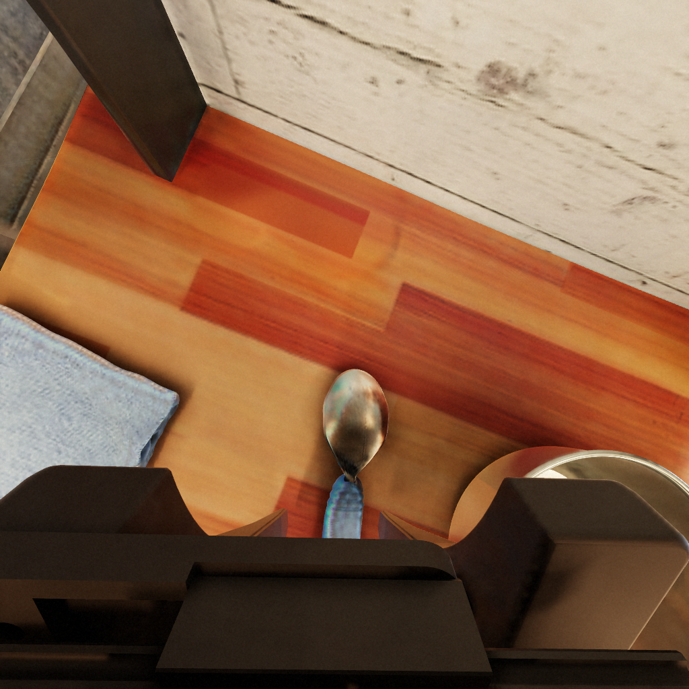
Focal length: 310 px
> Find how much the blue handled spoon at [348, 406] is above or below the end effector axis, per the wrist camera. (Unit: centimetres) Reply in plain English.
On the wrist cam picture, the blue handled spoon at [348, 406] is away from where the fingers aim, vertically, by 4.7 cm up.
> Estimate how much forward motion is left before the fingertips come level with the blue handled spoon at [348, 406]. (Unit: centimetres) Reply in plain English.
The axial distance from the jaws to the blue handled spoon at [348, 406] is 2.1 cm.
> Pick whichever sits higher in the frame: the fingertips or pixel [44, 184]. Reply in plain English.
Pixel [44, 184] is higher in the frame.
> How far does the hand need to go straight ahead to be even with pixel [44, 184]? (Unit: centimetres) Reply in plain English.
In the pointing direction, the distance still to close between the jaws and pixel [44, 184] is 7.2 cm.
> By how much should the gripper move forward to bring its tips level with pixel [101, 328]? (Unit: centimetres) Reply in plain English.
Depth-wise, along the approach, pixel [101, 328] lies in front of the fingers by 4.3 cm.
